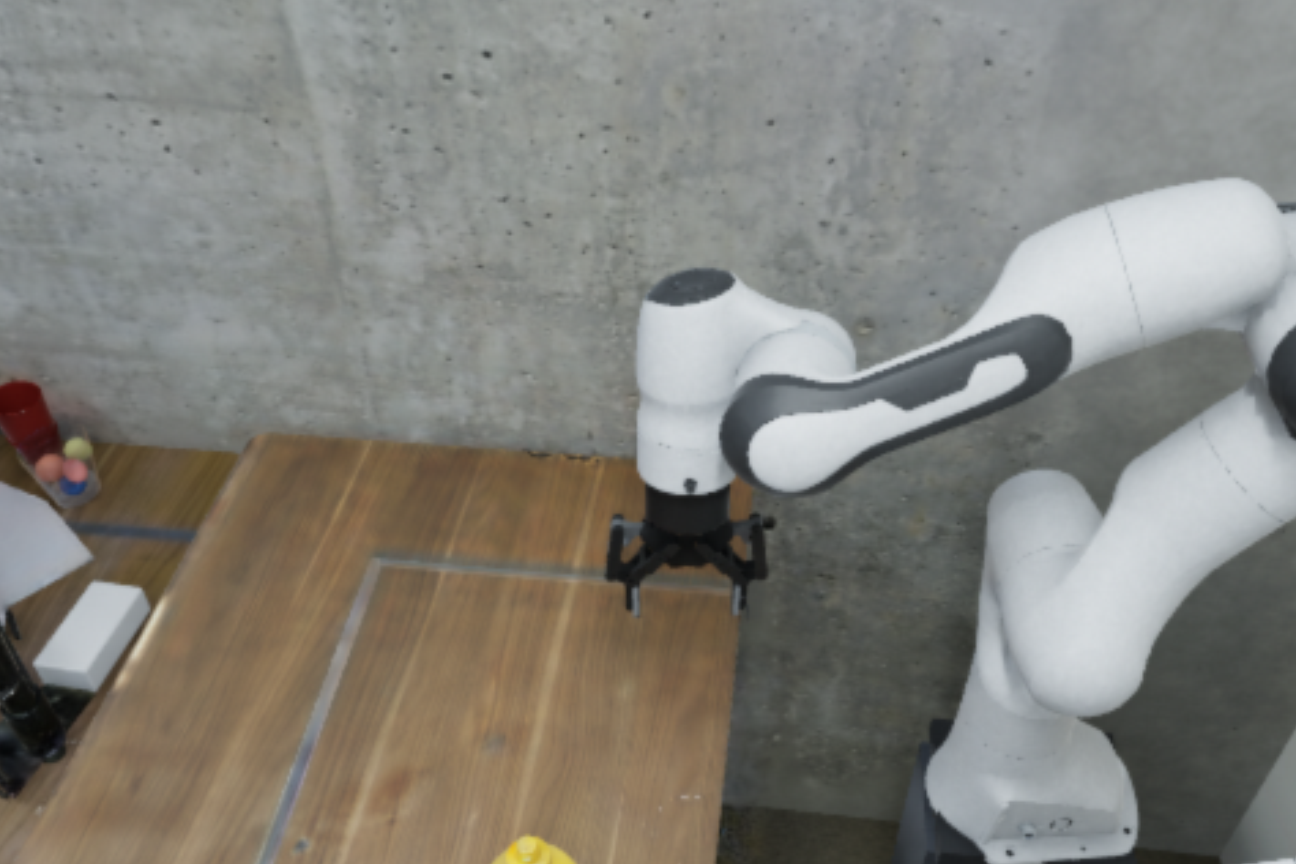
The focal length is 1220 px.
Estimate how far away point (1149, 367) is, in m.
1.539
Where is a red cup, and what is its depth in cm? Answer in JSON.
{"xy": [20, 419], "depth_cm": 171.3}
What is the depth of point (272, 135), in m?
1.467
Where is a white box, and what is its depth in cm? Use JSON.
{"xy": [66, 660], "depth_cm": 149.2}
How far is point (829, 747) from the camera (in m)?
2.169
